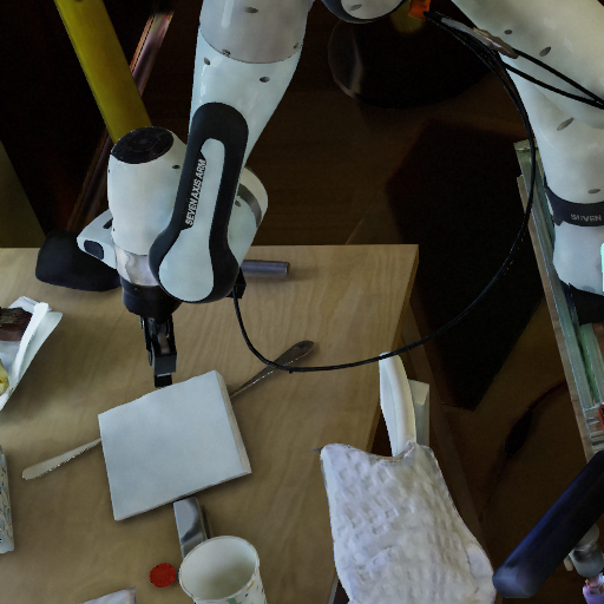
What distance is pixel 527,330 from the camera at?
3.73 m
Quick one: pixel 277,100 or the silver utensil at 295,349, which is farther out from the camera?
the silver utensil at 295,349
What's the depth of the steel spoon at 44,466 in this frame?
2.77 m
Where along the depth axis is pixel 527,255, counting from the camera?
3.85 m
Would pixel 150,476 be more than 4.4 m from the camera in this shot?
no
how far is the silver utensil at 295,349 from the steel spoon at 44,466 in real life
0.34 m
